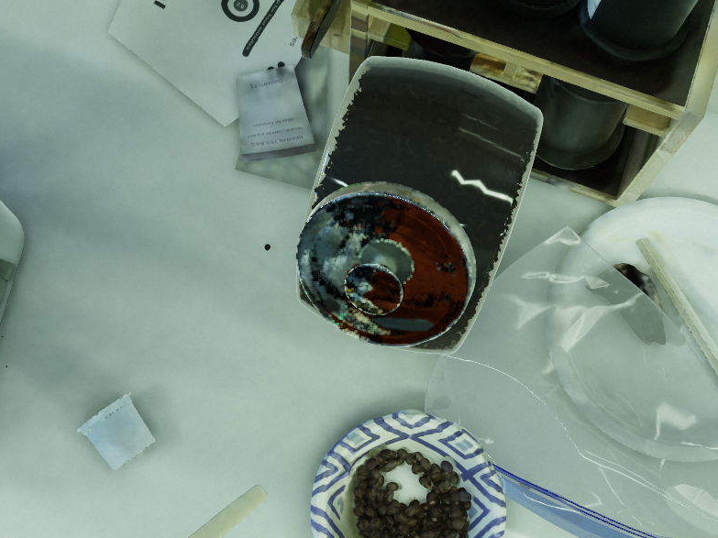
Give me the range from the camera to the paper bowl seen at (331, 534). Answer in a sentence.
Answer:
The paper bowl seen at (331, 534) sits 80.3 cm from the camera.
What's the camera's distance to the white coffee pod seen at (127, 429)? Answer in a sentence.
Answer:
The picture puts the white coffee pod seen at (127, 429) at a depth of 81.3 cm.
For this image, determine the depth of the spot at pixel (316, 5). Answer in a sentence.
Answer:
Relative to the camera, the spot at pixel (316, 5) sits at a depth of 80.5 cm.
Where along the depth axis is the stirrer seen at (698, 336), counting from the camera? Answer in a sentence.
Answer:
The distance from the camera to the stirrer seen at (698, 336) is 87.5 cm.
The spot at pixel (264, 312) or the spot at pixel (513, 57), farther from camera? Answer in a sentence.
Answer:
From the camera's viewpoint, the farther of the spot at pixel (264, 312) and the spot at pixel (513, 57) is the spot at pixel (264, 312).
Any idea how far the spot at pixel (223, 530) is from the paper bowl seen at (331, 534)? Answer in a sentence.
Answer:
Going straight from the spot at pixel (223, 530) to the paper bowl seen at (331, 534) covers 17.7 cm.
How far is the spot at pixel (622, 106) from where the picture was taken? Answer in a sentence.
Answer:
The spot at pixel (622, 106) sits 81.0 cm from the camera.
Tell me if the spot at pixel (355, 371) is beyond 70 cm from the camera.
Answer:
Yes.
